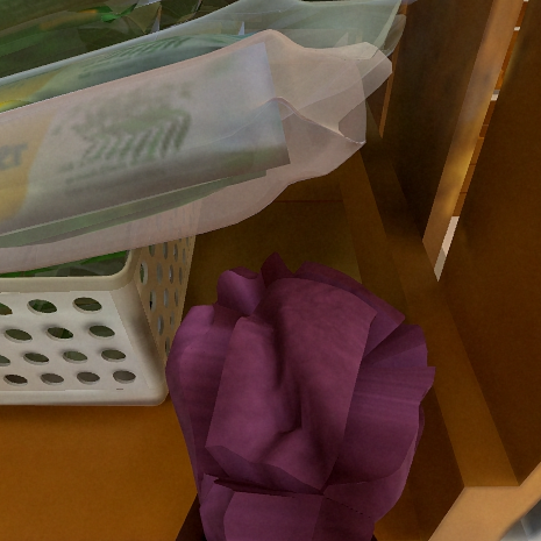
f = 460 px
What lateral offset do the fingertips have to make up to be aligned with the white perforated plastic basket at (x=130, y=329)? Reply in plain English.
Estimate: 5.5 cm to the left.

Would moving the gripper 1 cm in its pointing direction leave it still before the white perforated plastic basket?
yes

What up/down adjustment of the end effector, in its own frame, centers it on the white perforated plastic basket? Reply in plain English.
Jog 6.0 cm up.

